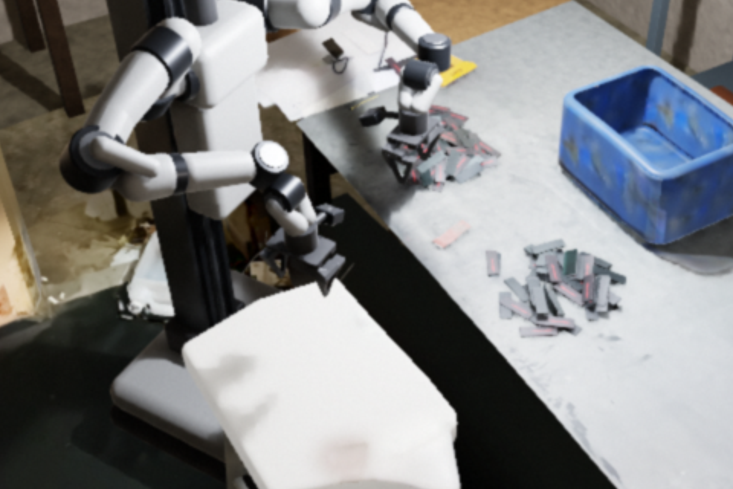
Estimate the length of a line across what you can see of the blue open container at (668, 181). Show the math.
Real span ≈ 29.3 cm
Edges: (609, 212), (697, 93)
Span in pixels = √((697 − 609)² + (212 − 93)²) = 148 px
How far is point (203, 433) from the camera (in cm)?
224.6
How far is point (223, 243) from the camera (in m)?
2.26
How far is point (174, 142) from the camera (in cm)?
201.1
